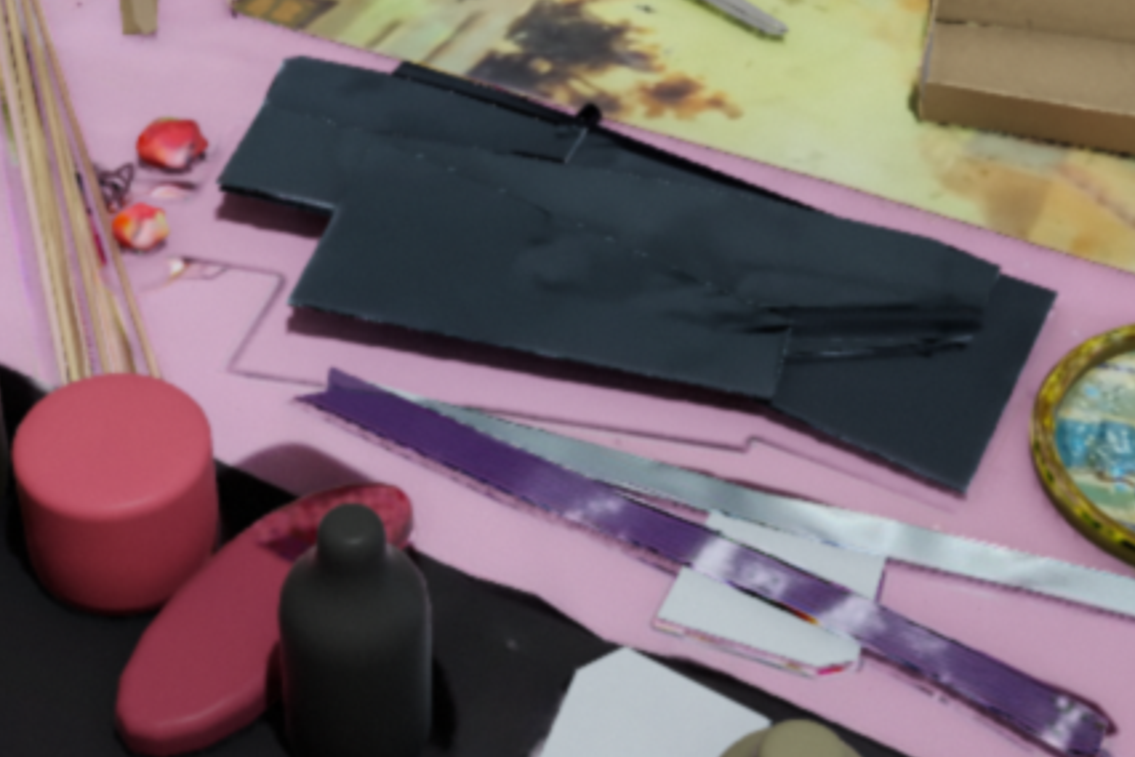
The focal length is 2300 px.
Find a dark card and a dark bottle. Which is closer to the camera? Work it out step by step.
Dark card: at (281, 145), depth ≈ 81.2 cm
Dark bottle: at (326, 627), depth ≈ 59.4 cm
Depths: 59.4 < 81.2
Answer: dark bottle
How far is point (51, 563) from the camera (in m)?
0.673
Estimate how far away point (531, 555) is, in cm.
70.1
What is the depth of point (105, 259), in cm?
80.7
